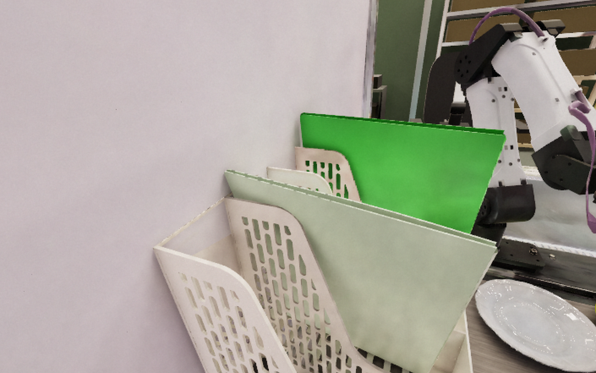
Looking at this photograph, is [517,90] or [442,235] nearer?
[442,235]

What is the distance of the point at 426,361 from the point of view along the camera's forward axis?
0.965ft

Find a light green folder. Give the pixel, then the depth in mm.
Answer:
(386, 302), 244 mm

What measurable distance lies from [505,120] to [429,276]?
41.4 centimetres

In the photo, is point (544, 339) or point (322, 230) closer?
point (322, 230)

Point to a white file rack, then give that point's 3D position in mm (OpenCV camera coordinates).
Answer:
[213,277], at (-59, 64, 176)

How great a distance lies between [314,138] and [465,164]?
0.191 metres

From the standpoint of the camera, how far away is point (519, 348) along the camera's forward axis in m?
0.351

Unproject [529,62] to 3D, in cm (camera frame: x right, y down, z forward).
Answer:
(33.5, -18.0, 36.8)

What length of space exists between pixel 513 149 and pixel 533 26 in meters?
0.186

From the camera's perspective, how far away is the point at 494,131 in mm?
254

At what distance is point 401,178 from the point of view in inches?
12.99

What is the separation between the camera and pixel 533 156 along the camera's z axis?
36.2cm

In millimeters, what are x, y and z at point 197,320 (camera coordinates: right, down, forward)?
(-87, 117, 219)

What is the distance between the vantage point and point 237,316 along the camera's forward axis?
187mm

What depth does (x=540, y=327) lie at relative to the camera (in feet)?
1.266

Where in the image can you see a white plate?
(572, 343)

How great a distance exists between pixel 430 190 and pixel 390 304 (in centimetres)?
15.2

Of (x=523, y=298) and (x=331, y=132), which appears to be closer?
(x=331, y=132)

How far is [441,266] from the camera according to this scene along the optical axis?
17.0 centimetres
